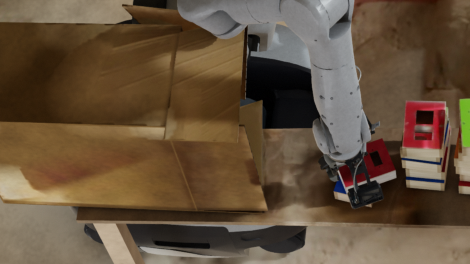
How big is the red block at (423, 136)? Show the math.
Physical size ~ 11.7 cm
Opposite edges: (422, 156), (426, 101)
Size in pixels = sqrt((426 - 422)**2 + (156 - 101)**2) = 55 px
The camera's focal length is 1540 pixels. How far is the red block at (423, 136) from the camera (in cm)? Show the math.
Depth = focal length * physical size / size in pixels = 1540 * 11.7 / 55 = 327.6 cm
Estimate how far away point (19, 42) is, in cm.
317.5
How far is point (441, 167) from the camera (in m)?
3.222
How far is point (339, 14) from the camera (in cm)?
279.2
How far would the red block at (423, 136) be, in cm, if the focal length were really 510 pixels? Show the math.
Depth = focal length * physical size / size in pixels = 510 * 11.7 / 55 = 108.5 cm
